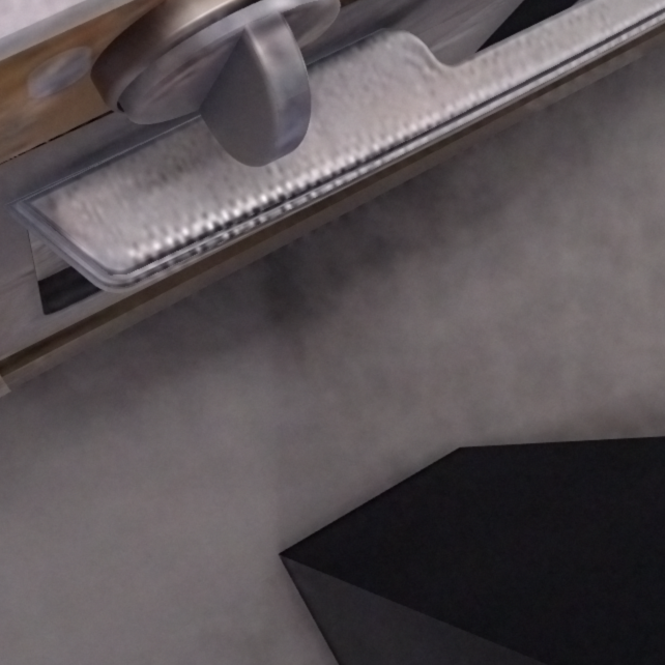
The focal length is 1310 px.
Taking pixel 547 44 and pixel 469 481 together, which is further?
pixel 469 481

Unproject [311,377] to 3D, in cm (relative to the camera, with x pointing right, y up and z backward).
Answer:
(-1.4, -2.9, -85.3)

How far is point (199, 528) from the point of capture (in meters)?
0.829

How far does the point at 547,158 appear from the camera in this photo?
902mm

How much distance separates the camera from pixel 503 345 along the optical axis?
0.882 metres

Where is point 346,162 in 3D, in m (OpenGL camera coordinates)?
(0.004, 0.048, -0.365)

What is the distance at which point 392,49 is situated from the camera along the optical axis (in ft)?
1.219

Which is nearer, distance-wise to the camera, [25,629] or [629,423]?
[25,629]

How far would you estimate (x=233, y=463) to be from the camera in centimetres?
83.7

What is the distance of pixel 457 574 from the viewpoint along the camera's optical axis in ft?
1.722

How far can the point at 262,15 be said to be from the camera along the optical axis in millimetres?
260

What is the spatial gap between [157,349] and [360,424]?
141 mm

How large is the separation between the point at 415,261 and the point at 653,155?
0.191 metres

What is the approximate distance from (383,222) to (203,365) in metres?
0.155

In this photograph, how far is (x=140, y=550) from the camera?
82.0 cm

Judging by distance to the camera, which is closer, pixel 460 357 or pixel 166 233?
pixel 166 233

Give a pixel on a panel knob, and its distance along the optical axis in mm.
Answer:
(246, 114), 280 mm

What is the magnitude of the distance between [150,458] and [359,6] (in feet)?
1.716
